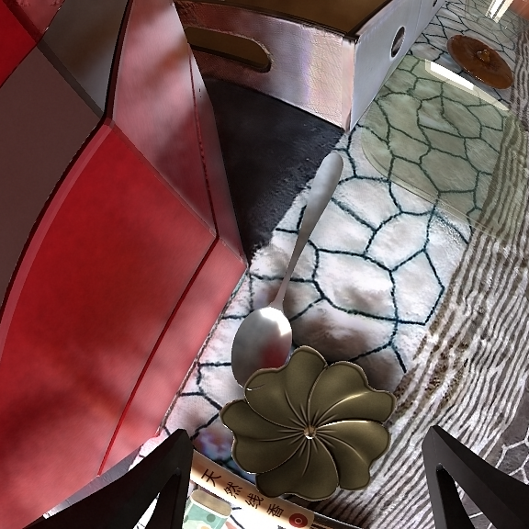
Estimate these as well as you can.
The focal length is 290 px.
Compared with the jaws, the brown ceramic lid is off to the right.
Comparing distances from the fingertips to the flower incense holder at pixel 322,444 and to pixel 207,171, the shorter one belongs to the flower incense holder.
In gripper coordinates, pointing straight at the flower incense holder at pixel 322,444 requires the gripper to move down.
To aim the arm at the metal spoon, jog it 2 cm to the left and 2 cm up.
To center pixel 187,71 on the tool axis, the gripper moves 5 cm to the left and 13 cm up.
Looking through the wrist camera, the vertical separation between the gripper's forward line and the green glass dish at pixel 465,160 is 10 cm up.
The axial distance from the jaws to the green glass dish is 10 cm.
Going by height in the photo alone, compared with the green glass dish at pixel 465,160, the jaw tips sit lower.
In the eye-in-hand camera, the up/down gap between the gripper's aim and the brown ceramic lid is 20 cm up.
